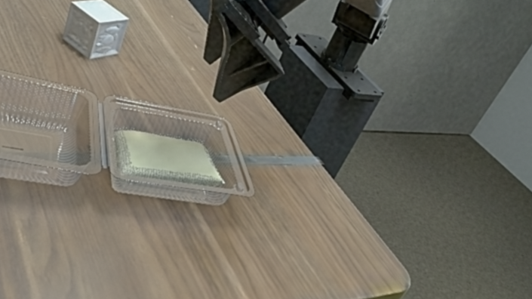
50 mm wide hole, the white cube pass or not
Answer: No.
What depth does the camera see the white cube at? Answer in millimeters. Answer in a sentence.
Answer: That's 741 mm.
